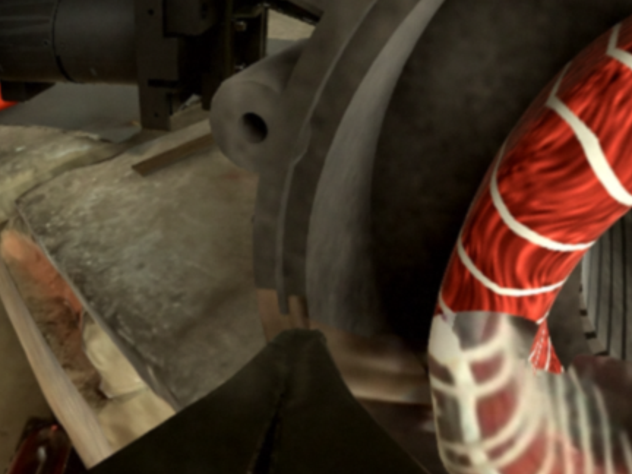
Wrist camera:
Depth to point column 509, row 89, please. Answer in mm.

Somewhere near 115 mm.

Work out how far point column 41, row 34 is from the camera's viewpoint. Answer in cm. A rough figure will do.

Close to 24 cm.

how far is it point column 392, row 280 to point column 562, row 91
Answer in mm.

Around 80 mm, point to point.

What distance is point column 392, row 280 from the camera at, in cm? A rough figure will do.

I'd say 16 cm.

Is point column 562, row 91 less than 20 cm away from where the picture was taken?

yes

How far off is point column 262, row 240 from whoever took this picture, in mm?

About 111 mm from the camera.

